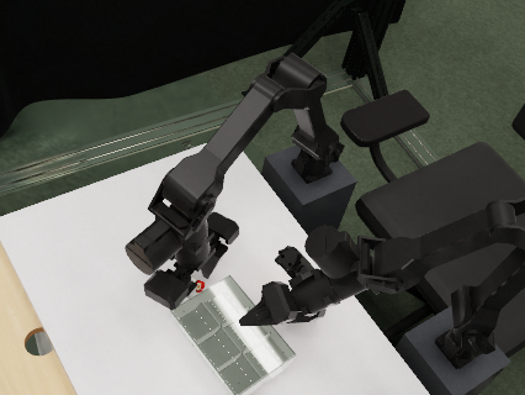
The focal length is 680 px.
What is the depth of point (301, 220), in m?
1.398
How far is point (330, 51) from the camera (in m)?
2.612
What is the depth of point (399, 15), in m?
2.761
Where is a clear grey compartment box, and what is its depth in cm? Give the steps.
Pixel: (261, 348)
Opposite edges: (200, 292), (267, 381)
Size in the image = √((267 − 200)² + (381 − 292)²) = 111 px
Actual size ≈ 18.2 cm
Distance = focal length × actual size ÷ size in the image = 680 × 18.2 ÷ 111 = 111.5 cm
